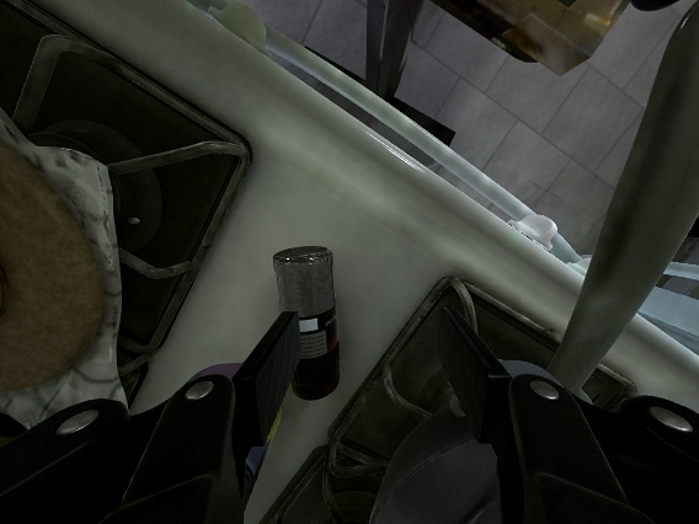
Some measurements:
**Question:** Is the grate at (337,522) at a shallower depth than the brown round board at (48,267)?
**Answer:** No

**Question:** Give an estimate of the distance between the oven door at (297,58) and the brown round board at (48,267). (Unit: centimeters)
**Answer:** About 30.2 cm

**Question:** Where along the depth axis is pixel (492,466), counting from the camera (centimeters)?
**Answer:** About 18.5 cm

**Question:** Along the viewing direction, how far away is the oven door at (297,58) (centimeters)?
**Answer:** About 27.2 cm

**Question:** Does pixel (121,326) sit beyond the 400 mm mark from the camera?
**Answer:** No

